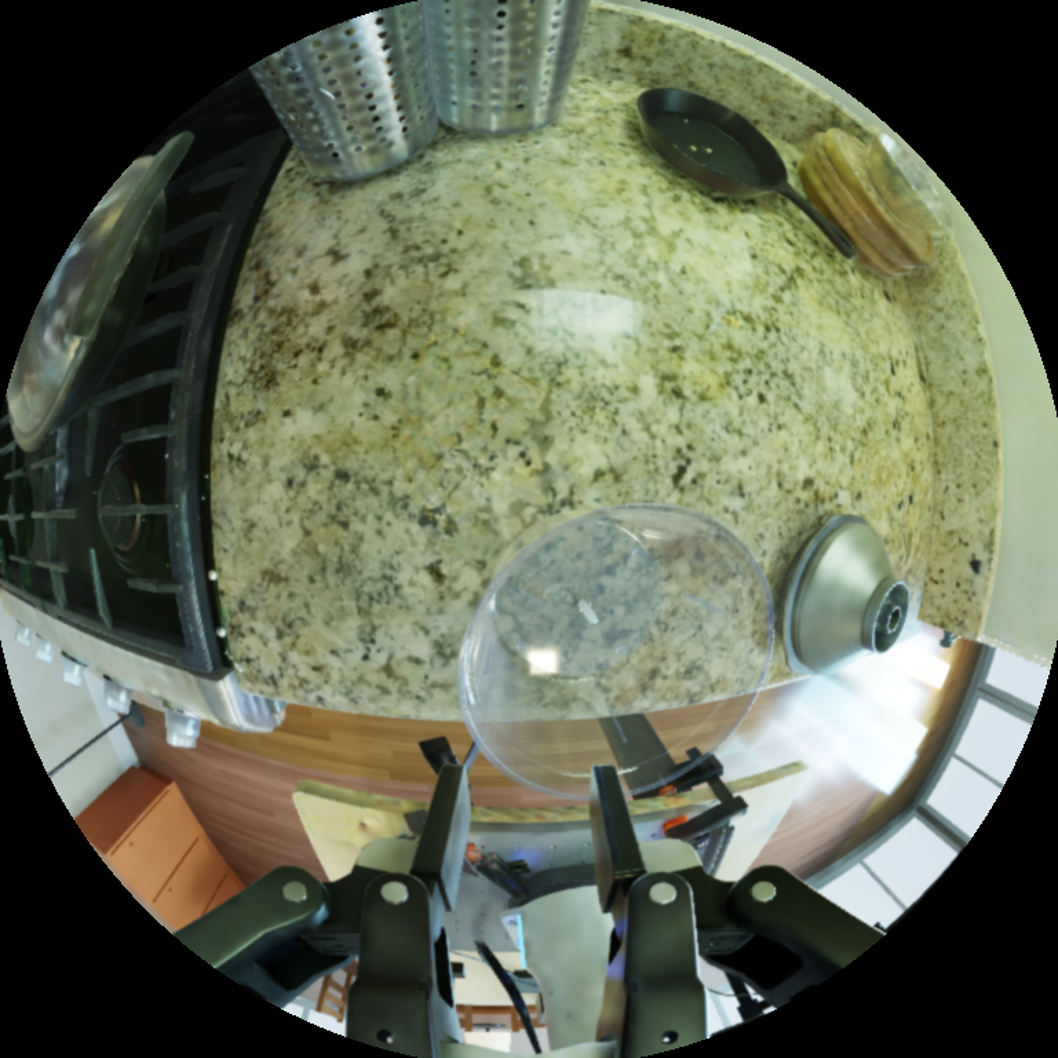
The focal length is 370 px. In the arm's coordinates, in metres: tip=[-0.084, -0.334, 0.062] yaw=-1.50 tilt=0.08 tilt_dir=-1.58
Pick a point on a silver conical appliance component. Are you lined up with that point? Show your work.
Silver conical appliance component: at (834, 586)
Going straight down, the gripper lands at: (510, 618)
Gap right in the image ≈ 0.220 m
Gap up in the image ≈ 0.019 m
Image right, in the arm's axes = (cos(yaw), sin(yaw)) = (cos(-1.50), sin(-1.50)) = (0.071, -0.997)
Image up, in the arm's axes = (-sin(yaw), cos(yaw)) = (0.997, 0.071)
Move = gap right · image right + gap up · image up = 0.220 · (0.071, -0.997) + 0.019 · (0.997, 0.071) = (0.035, -0.218) m
New position = tip + move = (-0.084, -0.334) + (0.035, -0.218) = (-0.049, -0.552) m
Distance to move = √(0.035² + (-0.218)²) = 0.221 m
Lined up (within 0.02 m)? 0.221 ≥ 0.02, so no
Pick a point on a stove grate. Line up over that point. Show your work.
Stove grate: at (211, 283)
Going straight down, the gripper lands at: (510, 618)
Gap right in the image ≈ -0.231 m
Gap up in the image ≈ 0.250 m
Image right, in the arm's axes = (cos(yaw), sin(yaw)) = (cos(-1.50), sin(-1.50)) = (0.071, -0.997)
Image up, in the arm's axes = (-sin(yaw), cos(yaw)) = (0.997, 0.071)
Move = gap right · image right + gap up · image up = -0.231 · (0.071, -0.997) + 0.250 · (0.997, 0.071) = (0.233, 0.248) m
New position = tip + move = (-0.084, -0.334) + (0.233, 0.248) = (0.149, -0.086) m
Distance to move = √(0.233² + 0.248²) = 0.340 m
Already lined up (within 0.02 m)? 0.340 ≥ 0.02, so no
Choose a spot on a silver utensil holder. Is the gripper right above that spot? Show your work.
Silver utensil holder: at (353, 145)
Going straight down, the gripper lands at: (510, 618)
Gap right in the image ≈ -0.117 m
Gap up in the image ≈ 0.340 m
Image right, in the arm's axes = (cos(yaw), sin(yaw)) = (cos(-1.50), sin(-1.50)) = (0.071, -0.997)
Image up, in the arm's axes = (-sin(yaw), cos(yaw)) = (0.997, 0.071)
Move = gap right · image right + gap up · image up = -0.117 · (0.071, -0.997) + 0.340 · (0.997, 0.071) = (0.331, 0.141) m
New position = tip + move = (-0.084, -0.334) + (0.331, 0.141) = (0.247, -0.193) m
Distance to move = √(0.331² + 0.141²) = 0.360 m
Lined up (within 0.02 m)? 0.360 ≥ 0.02, so no
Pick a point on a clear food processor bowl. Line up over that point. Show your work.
Clear food processor bowl: at (576, 616)
Going straight down, the gripper lands at: (510, 618)
Gap right in the image ≈ 0.042 m
Gap up in the image ≈ 0.000 m
Image right, in the arm's axes = (cos(yaw), sin(yaw)) = (cos(-1.50), sin(-1.50)) = (0.071, -0.997)
Image up, in the arm's axes = (-sin(yaw), cos(yaw)) = (0.997, 0.071)
Move = gap right · image right + gap up · image up = 0.042 · (0.071, -0.997) + 0.000 · (0.997, 0.071) = (0.003, -0.042) m
New position = tip + move = (-0.084, -0.334) + (0.003, -0.042) = (-0.081, -0.376) m
Distance to move = √(0.003² + (-0.042)²) = 0.042 m
Already lined up (within 0.02 m)? 0.042 ≥ 0.02, so no
